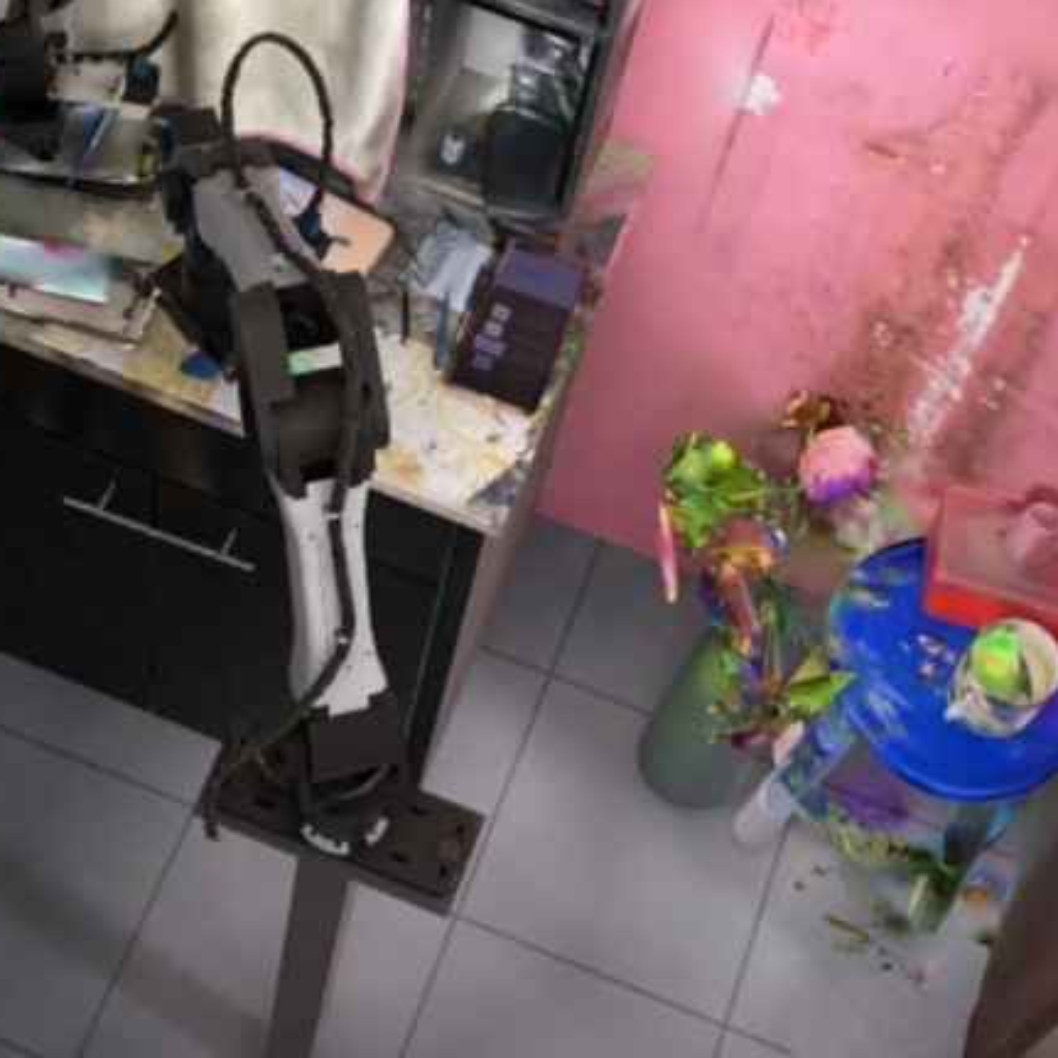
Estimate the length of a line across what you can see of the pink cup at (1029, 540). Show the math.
Real span ≈ 6.3 cm
Edges: (1020, 561), (1047, 506)
Span in pixels = √((1047 - 1020)² + (561 - 506)²) = 61 px
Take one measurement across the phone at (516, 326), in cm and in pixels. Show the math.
Real span ≈ 8.4 cm
Edges: (476, 309), (564, 347)
Span in pixels = √((564 - 476)² + (347 - 309)²) = 96 px
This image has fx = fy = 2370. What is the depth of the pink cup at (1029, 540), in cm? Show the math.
Distance from the camera = focal length × real span / span in pixels = 2370 × 6.3 / 61 = 244.8 cm
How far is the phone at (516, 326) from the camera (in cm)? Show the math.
Distance from the camera = focal length × real span / span in pixels = 2370 × 8.4 / 96 = 207.4 cm
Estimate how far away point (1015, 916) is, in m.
2.524
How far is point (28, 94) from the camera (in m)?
2.028
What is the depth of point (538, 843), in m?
2.581
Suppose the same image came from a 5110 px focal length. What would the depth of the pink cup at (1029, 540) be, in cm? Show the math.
Distance from the camera = focal length × real span / span in pixels = 5110 × 6.3 / 61 = 527.8 cm
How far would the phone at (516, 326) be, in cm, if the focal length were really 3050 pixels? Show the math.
Distance from the camera = focal length × real span / span in pixels = 3050 × 8.4 / 96 = 266.9 cm
